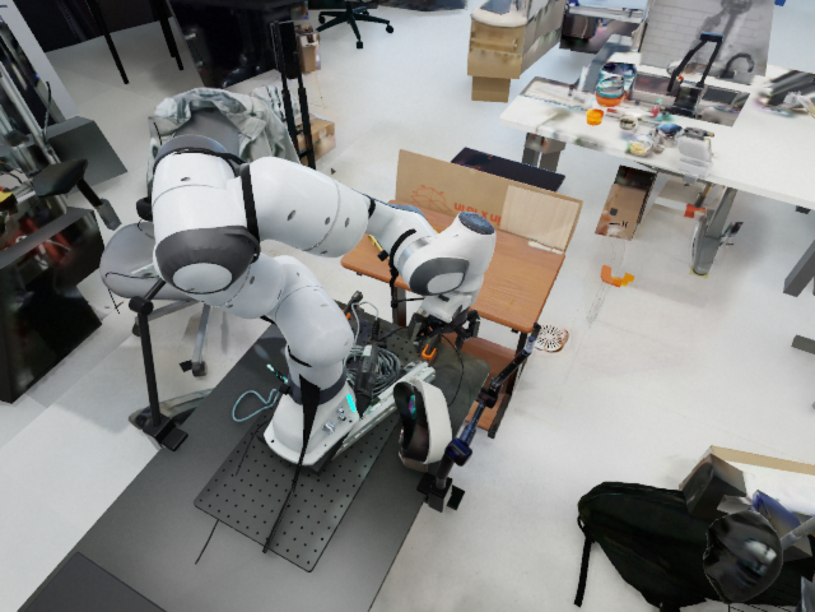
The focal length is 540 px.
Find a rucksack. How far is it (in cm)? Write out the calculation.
Position in the image: (641, 541)
Endpoints: (647, 486), (647, 603)
Apparent size = 603 - 486 = 117 px
Real size: about 35.0 cm
Depth = focal length * real size / apparent size = 540 * 35.0 / 117 = 161.5 cm
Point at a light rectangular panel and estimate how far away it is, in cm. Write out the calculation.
Position in the image: (548, 213)
Endpoints: (504, 204), (571, 227)
Apparent size = sqrt((571 - 504)^2 + (227 - 204)^2) = 71 px
Real size: about 21.3 cm
Depth = focal length * real size / apparent size = 540 * 21.3 / 71 = 162.0 cm
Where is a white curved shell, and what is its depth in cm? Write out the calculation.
Position in the image: (427, 426)
Endpoints: (418, 380), (427, 467)
Apparent size = sqrt((427 - 418)^2 + (467 - 380)^2) = 87 px
Real size: about 19.4 cm
Depth = focal length * real size / apparent size = 540 * 19.4 / 87 = 120.4 cm
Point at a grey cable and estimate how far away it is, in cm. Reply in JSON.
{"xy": [392, 379], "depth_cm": 133.9}
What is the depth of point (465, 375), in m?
1.381
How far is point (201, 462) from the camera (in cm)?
122.8
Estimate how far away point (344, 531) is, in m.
1.125
